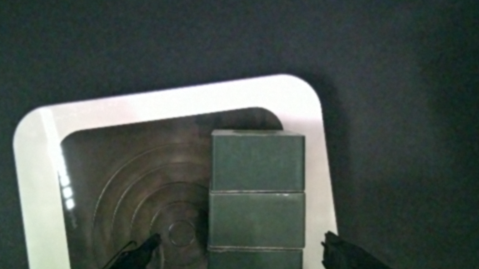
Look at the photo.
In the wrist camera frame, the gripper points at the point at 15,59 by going up.
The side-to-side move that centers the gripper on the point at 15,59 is thirteen centimetres to the left.
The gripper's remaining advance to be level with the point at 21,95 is eight centimetres.
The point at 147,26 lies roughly thirteen centimetres from the fingertips.
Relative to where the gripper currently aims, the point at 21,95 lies thirteen centimetres to the left and three centimetres up.
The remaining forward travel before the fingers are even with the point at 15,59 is nine centimetres.
